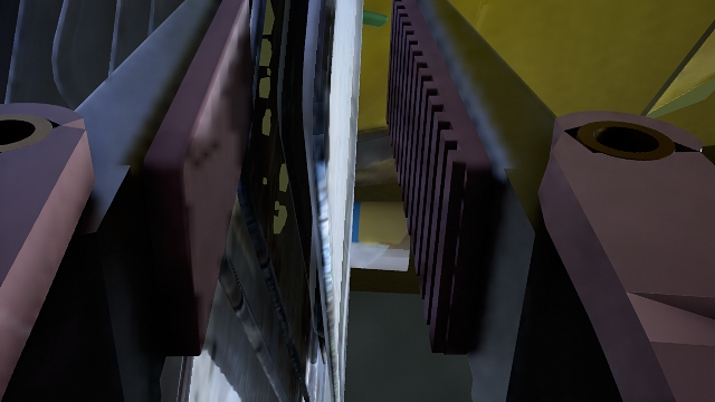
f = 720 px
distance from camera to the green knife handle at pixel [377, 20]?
About 85.5 centimetres
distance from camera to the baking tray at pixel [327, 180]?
About 10.8 centimetres
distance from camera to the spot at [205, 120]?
About 6.5 centimetres
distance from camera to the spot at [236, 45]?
About 8.9 centimetres
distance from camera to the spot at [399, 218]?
About 139.2 centimetres
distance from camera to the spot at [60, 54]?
About 15.1 centimetres
